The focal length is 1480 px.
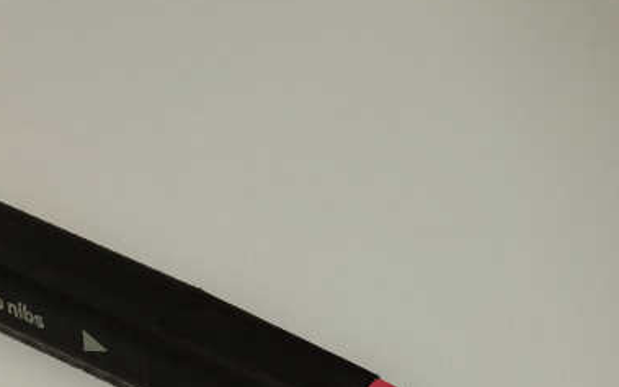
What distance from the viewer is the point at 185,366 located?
0.705ft

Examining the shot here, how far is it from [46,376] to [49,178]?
0.055 meters

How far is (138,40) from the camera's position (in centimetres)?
31.8

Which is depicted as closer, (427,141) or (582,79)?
(427,141)

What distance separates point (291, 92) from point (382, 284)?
0.065 metres

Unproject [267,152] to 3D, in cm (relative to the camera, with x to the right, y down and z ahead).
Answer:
(-0.8, -0.8, 28.4)

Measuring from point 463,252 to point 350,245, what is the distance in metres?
0.020

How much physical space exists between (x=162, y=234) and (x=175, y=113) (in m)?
0.040

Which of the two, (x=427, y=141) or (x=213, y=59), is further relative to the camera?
(x=213, y=59)

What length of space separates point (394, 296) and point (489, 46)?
0.297 ft

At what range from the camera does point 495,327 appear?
9.57 inches

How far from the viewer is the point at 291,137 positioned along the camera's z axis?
0.288m

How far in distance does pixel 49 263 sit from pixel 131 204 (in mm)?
42

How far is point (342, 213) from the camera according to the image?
26.8 cm

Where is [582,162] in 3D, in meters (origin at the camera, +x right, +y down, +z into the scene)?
(0.052, -0.006, 0.285)

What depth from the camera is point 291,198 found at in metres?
0.271

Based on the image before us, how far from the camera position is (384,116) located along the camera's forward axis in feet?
0.971

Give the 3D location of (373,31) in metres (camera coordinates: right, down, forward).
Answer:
(0.014, -0.035, 0.325)

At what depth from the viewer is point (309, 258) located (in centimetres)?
25.7

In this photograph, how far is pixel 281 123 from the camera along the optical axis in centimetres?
29.3
